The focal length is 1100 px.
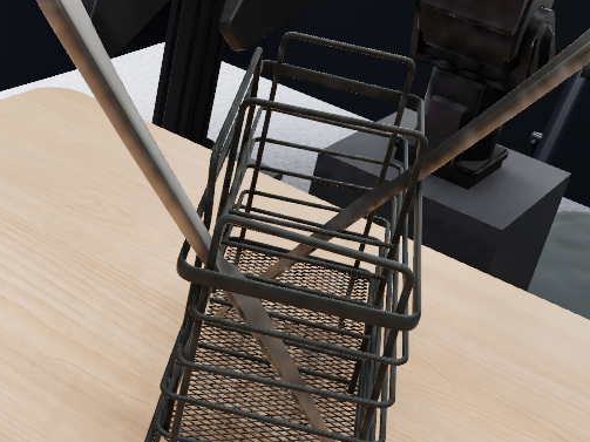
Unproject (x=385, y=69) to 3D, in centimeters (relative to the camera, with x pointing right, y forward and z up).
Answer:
(16.0, 200.4, 27.1)

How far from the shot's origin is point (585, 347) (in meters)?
0.610

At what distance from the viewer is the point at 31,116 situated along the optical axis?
28.49 inches

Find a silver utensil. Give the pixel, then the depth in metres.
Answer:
[89,51], 0.298 metres

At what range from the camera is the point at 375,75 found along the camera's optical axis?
201.8cm

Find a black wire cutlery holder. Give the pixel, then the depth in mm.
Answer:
[367,369], 467 mm

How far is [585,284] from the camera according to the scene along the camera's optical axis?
1.045m

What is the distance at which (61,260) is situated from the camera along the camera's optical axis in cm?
57.1

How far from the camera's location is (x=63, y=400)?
1.542 ft

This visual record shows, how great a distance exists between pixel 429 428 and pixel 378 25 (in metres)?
1.544

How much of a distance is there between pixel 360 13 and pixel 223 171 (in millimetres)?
1344

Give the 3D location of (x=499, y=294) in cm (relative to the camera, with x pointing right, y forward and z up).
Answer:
(11.7, 64.2, -4.3)

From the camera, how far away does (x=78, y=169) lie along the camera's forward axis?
0.670 meters

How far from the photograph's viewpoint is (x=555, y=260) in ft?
3.540

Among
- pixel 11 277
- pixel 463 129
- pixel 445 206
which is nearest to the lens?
pixel 463 129

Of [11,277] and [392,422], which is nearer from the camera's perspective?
[392,422]

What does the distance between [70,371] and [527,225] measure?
1.312 ft

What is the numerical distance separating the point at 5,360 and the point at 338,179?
346 mm

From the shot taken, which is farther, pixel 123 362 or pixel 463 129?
pixel 123 362
